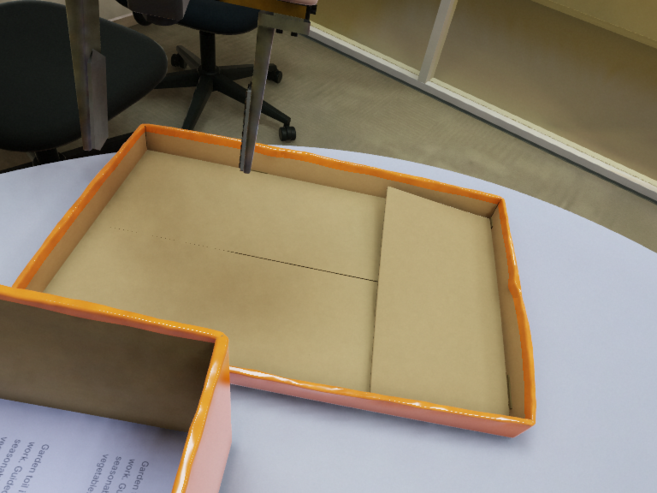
Operator: Tell me if the point at <21, 198> is farther away than the point at <346, 437>. (Y/N)
Robot: Y
Operator: Let me know the depth of the point at <440, 282>. Say it as you would aloud.
Robot: Four hundred sixty-three millimetres
Operator: Tell me how far into the scene the point at <39, 441> sits, measured from the camera. Say it as you would aloud.
Robot: Three hundred twenty-one millimetres
Operator: Looking at this photo, is the point at <197, 352> farther from the camera than the point at <29, 155>? (Y/N)
Robot: N
Operator: what is distance of the point at <284, 87> to the camera
Say it as you would aloud.
Robot: Two thousand sixty-eight millimetres
Operator: Length of the straight line joining the point at <197, 352> and the point at <440, 282>? Say it as you would aloud.
Robot: Two hundred seventy-four millimetres
Operator: Measure the straight-line distance from the point at <284, 87> to the point at <21, 198>. Say it as you would aloud.
Robot: One thousand seven hundred thirteen millimetres
